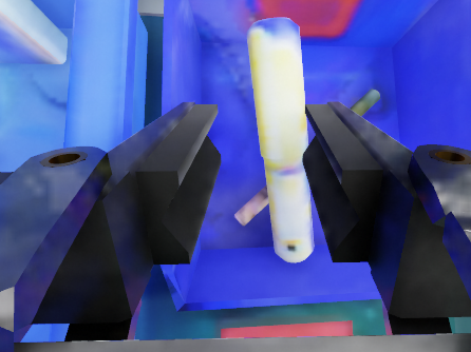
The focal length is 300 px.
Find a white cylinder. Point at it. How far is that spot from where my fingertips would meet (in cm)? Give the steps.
Where the fingertips would meet: at (261, 134), depth ~ 10.8 cm
White cylinder: at (289, 208), depth ~ 13.0 cm
Ahead = object depth - fingertip depth = 13.0 - 10.8 = 2.2 cm
Right of the fingertips ~ 1.1 cm
Down from the fingertips ~ 2.9 cm
Total distance = sqrt(ahead**2 + right**2 + down**2) = sqrt(2.2**2 + 1.1**2 + 2.9**2) = 3.8 cm
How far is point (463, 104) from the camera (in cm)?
12.5
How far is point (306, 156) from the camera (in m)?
0.106
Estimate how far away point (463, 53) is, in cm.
12.4
